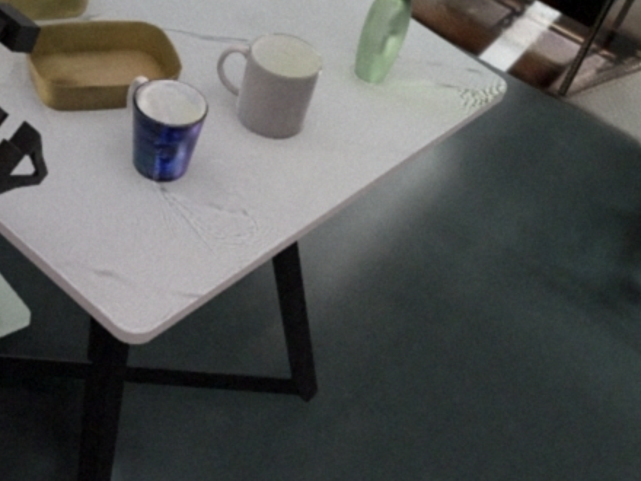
In camera coordinates, the white mug seen at [296, 66] has a depth of 1.217 m.
In camera coordinates, the spot at pixel [67, 61] has a depth of 1.203 m.
In camera coordinates, the blue-purple mug seen at [178, 107] has a depth of 1.102 m.
In camera coordinates, the spot at pixel [153, 178] has a depth of 1.093 m.
In camera coordinates, the pale green vase seen at [376, 34] has a depth of 1.269 m.
In camera coordinates, the spot at pixel [96, 110] has a depth of 1.155 m.
